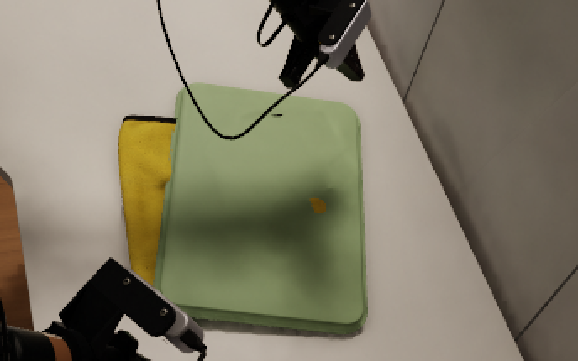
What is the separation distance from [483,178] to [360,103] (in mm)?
229

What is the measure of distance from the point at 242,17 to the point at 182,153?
0.308 m

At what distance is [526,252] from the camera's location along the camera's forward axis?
3.527ft

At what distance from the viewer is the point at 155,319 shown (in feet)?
1.895

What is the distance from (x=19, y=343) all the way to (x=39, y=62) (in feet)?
2.486

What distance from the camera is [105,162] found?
1155 millimetres

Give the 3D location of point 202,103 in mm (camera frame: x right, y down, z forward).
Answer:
(-120, -107, 1210)

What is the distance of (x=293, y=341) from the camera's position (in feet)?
3.416

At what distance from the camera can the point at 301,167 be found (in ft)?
3.861

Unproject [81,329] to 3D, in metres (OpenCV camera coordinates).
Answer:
(-0.147, 0.106, 0.611)

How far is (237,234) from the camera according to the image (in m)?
1.093

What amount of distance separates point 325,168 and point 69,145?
344mm

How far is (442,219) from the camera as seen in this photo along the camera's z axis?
118.7 centimetres

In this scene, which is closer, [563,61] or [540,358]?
[563,61]

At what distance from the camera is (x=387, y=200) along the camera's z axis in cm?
119.1

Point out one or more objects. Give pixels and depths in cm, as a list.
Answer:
- yellow towel [141,225]: 108.9 cm

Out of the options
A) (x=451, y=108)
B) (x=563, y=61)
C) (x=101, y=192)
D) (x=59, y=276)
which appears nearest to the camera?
(x=563, y=61)

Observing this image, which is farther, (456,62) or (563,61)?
(456,62)
